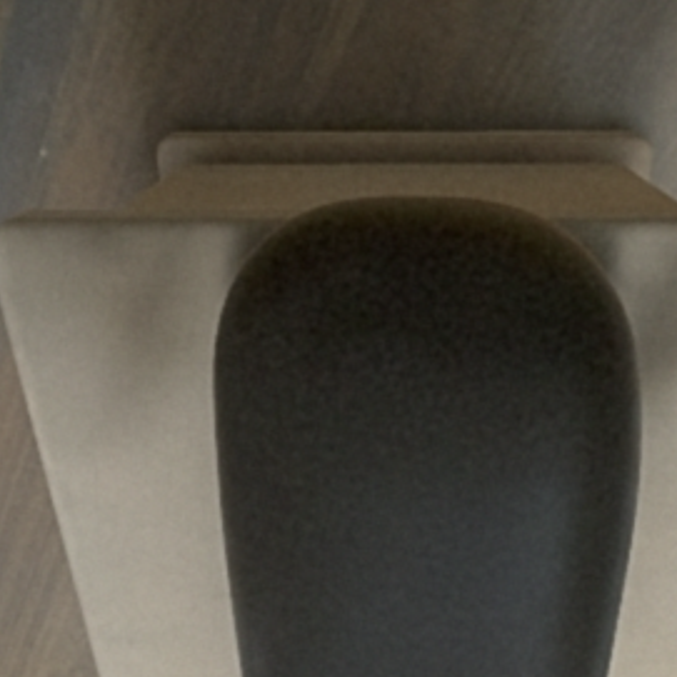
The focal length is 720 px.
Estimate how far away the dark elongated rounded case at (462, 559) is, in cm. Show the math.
Real size ≈ 6.4 cm
Edges: (225, 559), (629, 559)
Size in pixels = 629 − 225 = 404 px
Distance from the camera = focal length × real size ÷ size in pixels = 720 × 6.4 ÷ 404 = 11.4 cm
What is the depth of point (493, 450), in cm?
9.9
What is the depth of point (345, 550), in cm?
10.9
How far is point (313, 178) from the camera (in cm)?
19.7
